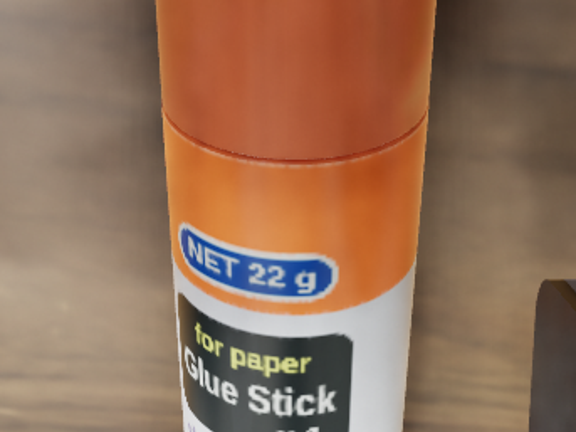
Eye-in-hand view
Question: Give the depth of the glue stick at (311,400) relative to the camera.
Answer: roughly 120 mm

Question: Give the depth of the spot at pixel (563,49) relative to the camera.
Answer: roughly 127 mm

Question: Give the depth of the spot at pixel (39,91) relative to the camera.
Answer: roughly 130 mm

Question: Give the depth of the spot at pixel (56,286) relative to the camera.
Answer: roughly 145 mm

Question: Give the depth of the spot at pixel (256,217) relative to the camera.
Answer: roughly 107 mm

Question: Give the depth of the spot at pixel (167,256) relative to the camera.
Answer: roughly 143 mm

